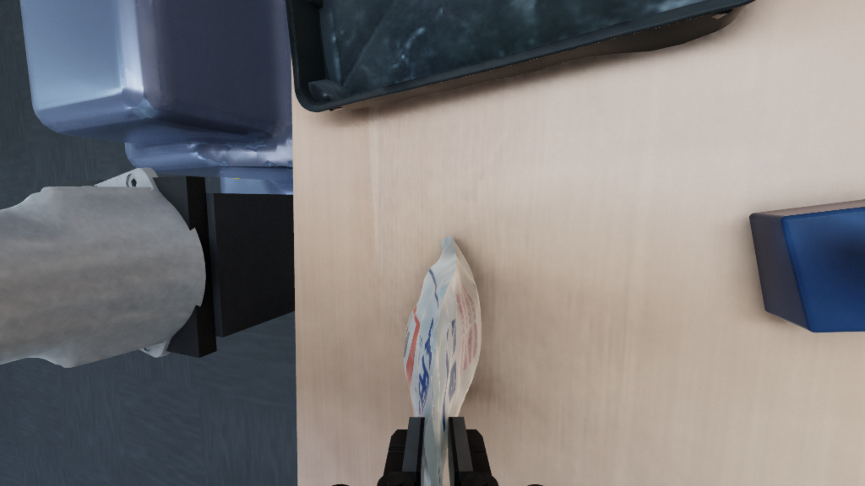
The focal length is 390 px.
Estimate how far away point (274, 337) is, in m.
1.32
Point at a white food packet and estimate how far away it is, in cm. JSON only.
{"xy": [448, 288], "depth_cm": 16.9}
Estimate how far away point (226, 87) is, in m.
0.45
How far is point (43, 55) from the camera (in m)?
0.42
